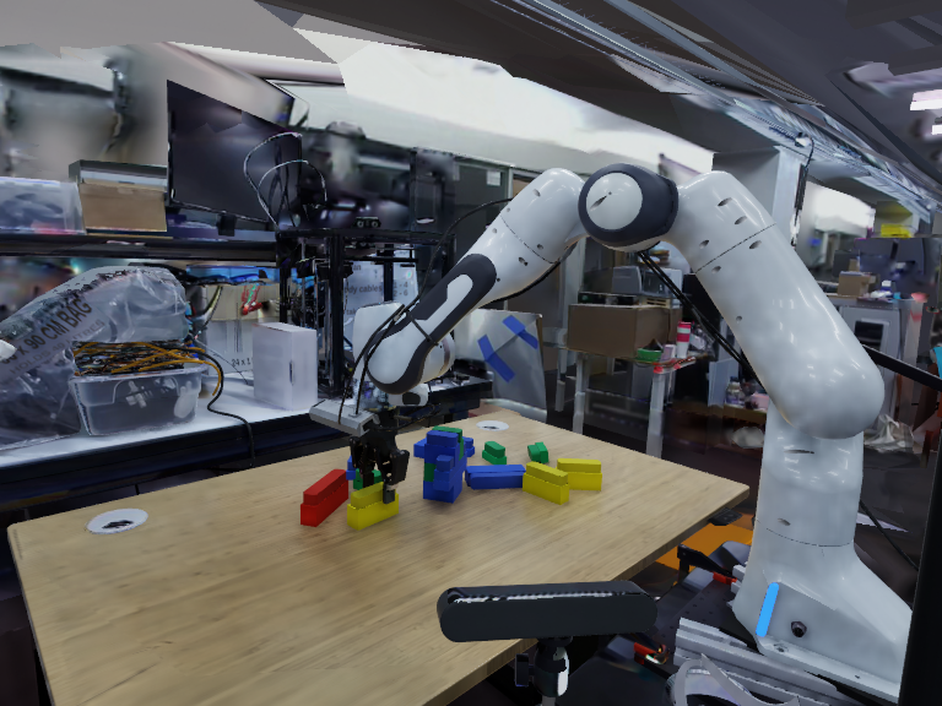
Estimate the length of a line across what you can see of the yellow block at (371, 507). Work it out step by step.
Real span ≈ 6.6 cm
Endpoints: (364, 487), (377, 522)
Span in the image = √((377 - 364)² + (522 - 487)²) = 37 px
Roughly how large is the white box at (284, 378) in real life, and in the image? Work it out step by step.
Real span ≈ 23.0 cm
Endpoints: (283, 323), (286, 409)
Span in the image = √((286 - 283)² + (409 - 323)²) = 86 px
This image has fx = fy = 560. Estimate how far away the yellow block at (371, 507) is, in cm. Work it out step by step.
Depth = focal length · real span / span in the image = 560 · 6.6 / 37 = 99.9 cm
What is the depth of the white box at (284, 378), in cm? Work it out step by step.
Depth = focal length · real span / span in the image = 560 · 23.0 / 86 = 149.8 cm
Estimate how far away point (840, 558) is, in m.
0.674
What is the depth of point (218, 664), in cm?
64.7
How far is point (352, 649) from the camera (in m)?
0.682
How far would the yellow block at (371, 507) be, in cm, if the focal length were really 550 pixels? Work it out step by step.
Depth = focal length · real span / span in the image = 550 · 6.6 / 37 = 98.1 cm
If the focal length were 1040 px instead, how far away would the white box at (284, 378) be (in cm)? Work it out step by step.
Depth = focal length · real span / span in the image = 1040 · 23.0 / 86 = 278.1 cm
